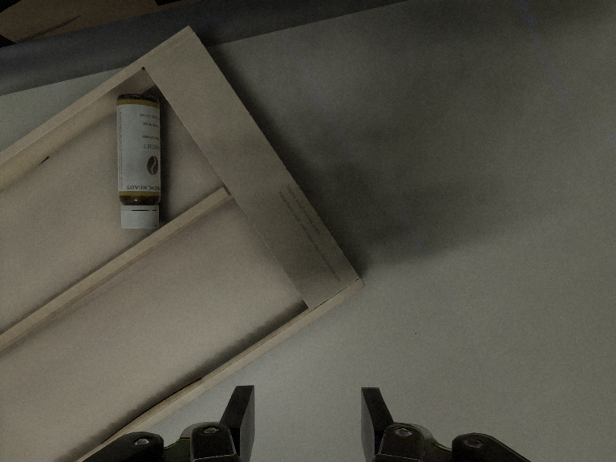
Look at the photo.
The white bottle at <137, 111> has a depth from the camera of 25.6 centimeters.
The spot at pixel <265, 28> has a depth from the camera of 28.3 centimeters.
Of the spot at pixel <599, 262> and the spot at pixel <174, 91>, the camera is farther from the spot at pixel <599, 262>.
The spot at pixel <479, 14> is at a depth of 28.6 centimeters.
